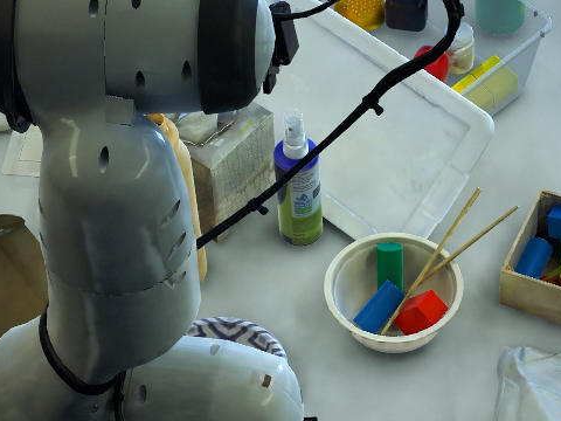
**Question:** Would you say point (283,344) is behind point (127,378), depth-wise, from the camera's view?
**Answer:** yes

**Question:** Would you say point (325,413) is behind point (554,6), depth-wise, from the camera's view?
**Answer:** no

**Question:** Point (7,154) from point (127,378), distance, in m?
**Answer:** about 0.98 meters

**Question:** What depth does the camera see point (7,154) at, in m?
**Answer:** about 2.57 meters

